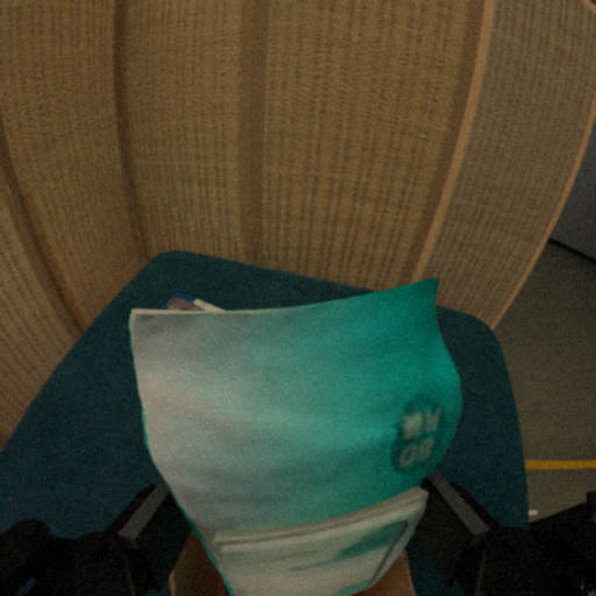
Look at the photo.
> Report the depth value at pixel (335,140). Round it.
69 cm
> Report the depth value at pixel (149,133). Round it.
73 cm
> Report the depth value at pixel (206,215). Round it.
89 cm
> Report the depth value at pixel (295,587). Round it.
7 cm
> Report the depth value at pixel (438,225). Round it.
82 cm
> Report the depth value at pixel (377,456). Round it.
6 cm
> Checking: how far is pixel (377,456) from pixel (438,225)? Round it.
91 cm
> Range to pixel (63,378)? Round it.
31 cm
